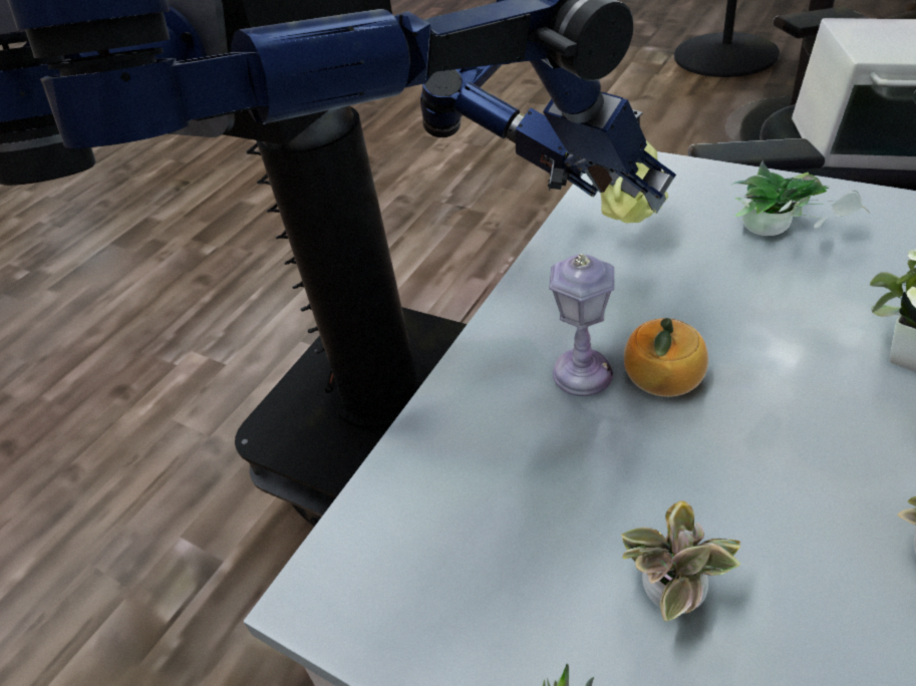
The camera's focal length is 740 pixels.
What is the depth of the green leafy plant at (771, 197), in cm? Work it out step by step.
True size ~ 11.7 cm
Endpoints: (742, 220), (805, 172)
Apparent size = sqrt((805 - 742)**2 + (220 - 172)**2) = 79 px
Distance = focal length * true size / apparent size = 740 * 11.7 / 79 = 109.6 cm
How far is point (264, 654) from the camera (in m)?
1.503
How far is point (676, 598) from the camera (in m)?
0.657
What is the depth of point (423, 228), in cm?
257.7
